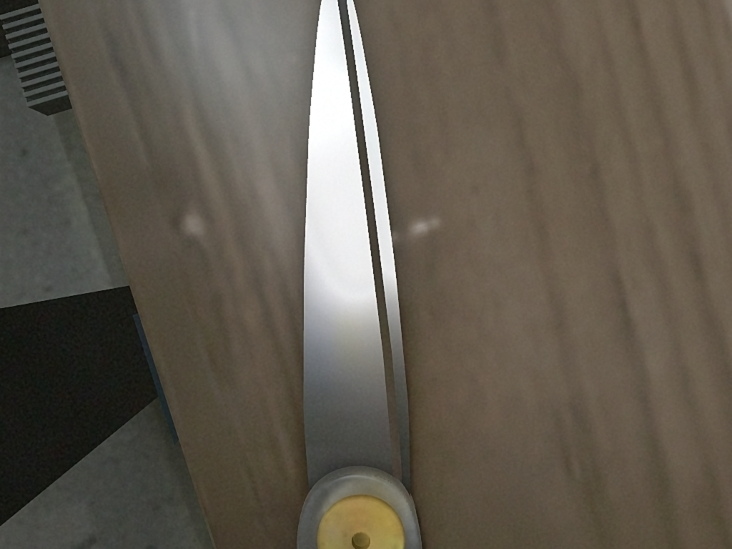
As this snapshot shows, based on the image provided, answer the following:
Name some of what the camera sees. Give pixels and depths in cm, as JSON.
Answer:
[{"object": "scissors", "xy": [369, 438], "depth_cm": 11.4}]

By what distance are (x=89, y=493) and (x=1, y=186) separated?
454 millimetres

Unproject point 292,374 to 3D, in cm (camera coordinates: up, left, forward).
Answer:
(-1.7, 1.3, 12.0)

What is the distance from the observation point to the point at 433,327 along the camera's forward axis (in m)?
0.120

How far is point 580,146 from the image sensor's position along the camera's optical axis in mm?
120

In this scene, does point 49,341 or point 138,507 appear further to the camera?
point 138,507

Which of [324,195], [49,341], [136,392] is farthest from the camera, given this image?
[136,392]

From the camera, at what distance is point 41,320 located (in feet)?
1.941

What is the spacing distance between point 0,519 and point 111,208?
16.46 inches

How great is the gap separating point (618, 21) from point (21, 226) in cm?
100.0

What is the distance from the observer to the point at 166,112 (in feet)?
0.385

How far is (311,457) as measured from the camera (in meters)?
0.114

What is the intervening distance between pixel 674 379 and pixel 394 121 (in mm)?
68

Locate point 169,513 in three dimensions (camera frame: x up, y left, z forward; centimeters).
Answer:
(-34.6, 28.4, 99.1)

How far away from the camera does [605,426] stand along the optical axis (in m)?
0.122

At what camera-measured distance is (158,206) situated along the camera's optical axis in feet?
0.386

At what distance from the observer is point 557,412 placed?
12.2 cm

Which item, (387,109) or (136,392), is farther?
(136,392)
